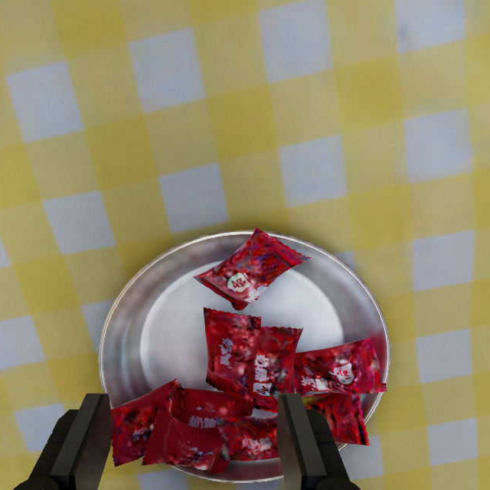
Q: How wide is the red wrapped candy located at x=225, y=351, so I know how far to open the claw (cm)? Just the number.
A: 2.3
Q: What distance separates the red wrapped candy located at x=225, y=351 from the camera (cm)? Just the number.
A: 20.8
